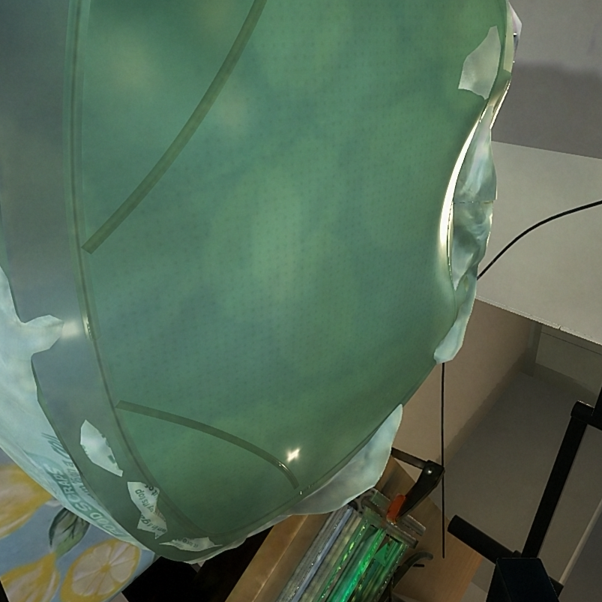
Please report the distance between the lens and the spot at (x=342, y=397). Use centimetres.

22.3 centimetres.

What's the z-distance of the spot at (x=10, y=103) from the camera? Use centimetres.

Estimated at 11.4 centimetres.

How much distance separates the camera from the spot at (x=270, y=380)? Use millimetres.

Approximately 187 millimetres.

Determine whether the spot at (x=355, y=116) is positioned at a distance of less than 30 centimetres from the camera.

Yes

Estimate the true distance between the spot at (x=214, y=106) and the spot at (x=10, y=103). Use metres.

0.047 metres

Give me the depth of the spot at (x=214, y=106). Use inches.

About 5.3 inches from the camera.

